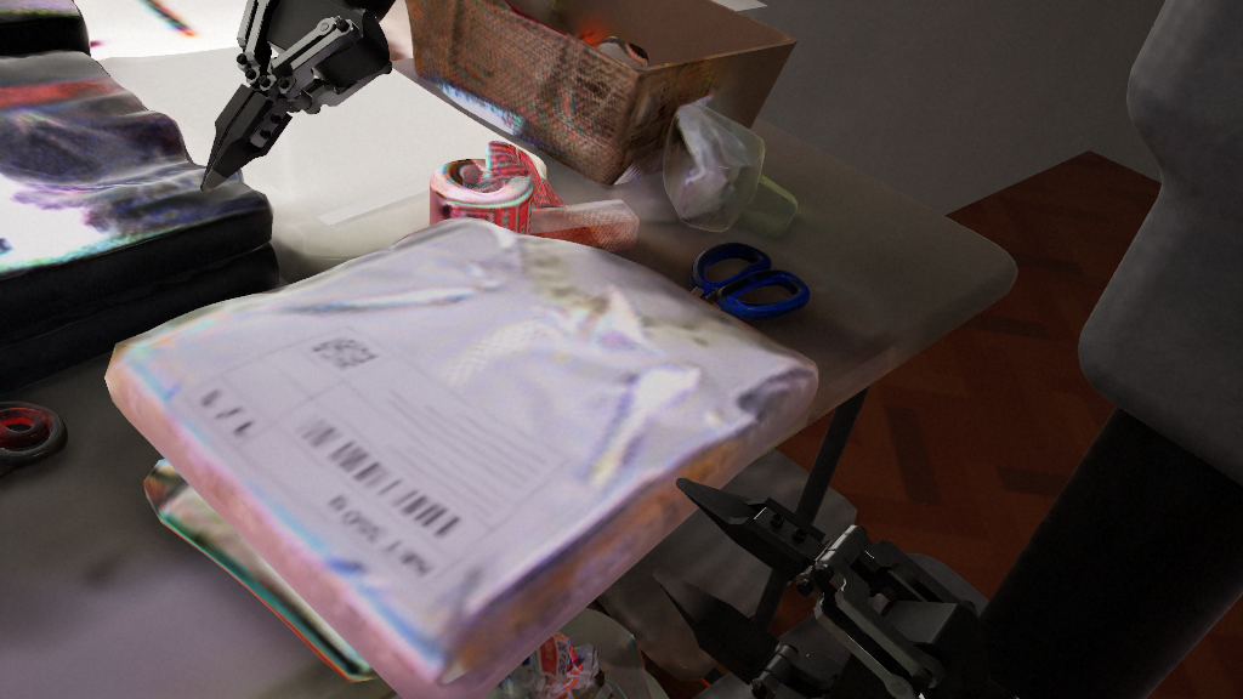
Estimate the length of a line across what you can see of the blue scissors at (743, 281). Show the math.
Actual size ≈ 9.2 cm
Edge pixels: (695, 257), (801, 310)
Size in pixels = √((801 − 695)² + (310 − 257)²) = 119 px
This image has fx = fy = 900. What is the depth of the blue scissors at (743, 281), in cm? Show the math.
Distance = focal length × actual size / size in pixels = 900 × 9.2 / 119 = 69.6 cm
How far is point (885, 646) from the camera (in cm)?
30.7
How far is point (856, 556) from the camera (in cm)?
32.6
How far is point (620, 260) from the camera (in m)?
0.525
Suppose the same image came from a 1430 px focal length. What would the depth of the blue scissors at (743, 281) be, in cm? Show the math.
Distance = focal length × actual size / size in pixels = 1430 × 9.2 / 119 = 110.6 cm
